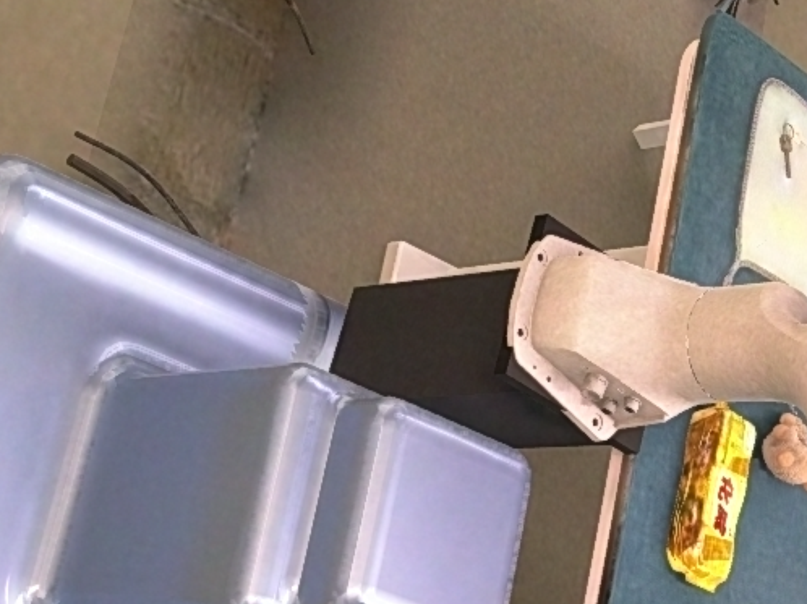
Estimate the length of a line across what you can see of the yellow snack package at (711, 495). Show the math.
Physical span ≈ 6.9 cm
Edge pixels: (679, 489), (743, 501)
Span in pixels = √((743 − 679)² + (501 − 489)²) = 65 px
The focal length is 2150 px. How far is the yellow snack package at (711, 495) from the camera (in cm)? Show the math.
Depth = focal length × physical span ÷ span in pixels = 2150 × 6.9 ÷ 65 = 228.2 cm
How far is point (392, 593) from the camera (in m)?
1.883
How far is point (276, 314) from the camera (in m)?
2.320
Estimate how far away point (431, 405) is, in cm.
224.1
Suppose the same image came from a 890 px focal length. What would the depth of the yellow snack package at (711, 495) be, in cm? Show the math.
Depth = focal length × physical span ÷ span in pixels = 890 × 6.9 ÷ 65 = 94.5 cm
